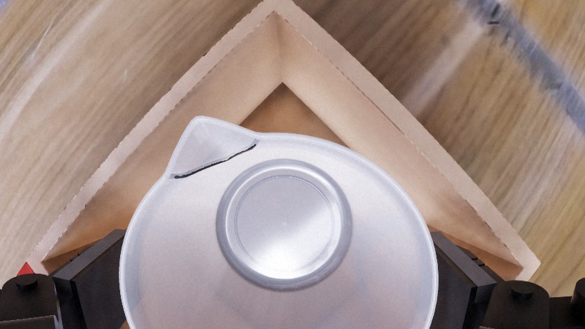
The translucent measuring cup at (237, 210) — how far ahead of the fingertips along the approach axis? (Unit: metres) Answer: 0.063 metres
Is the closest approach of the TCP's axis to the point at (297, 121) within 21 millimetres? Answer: no
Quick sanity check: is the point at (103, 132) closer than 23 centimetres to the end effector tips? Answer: yes
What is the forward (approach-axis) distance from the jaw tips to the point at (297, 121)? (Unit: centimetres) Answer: 7.3 centimetres
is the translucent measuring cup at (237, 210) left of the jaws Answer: yes
